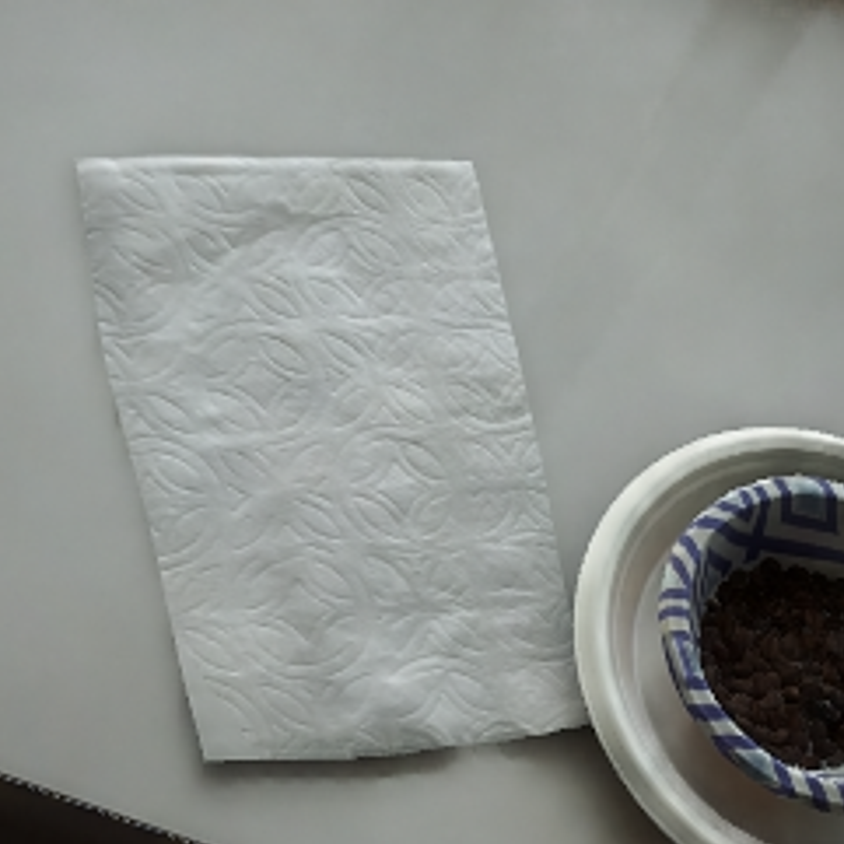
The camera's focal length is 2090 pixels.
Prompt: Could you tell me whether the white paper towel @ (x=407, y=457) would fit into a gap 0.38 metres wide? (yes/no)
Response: yes

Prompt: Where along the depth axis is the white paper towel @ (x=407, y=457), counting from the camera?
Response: roughly 0.879 metres

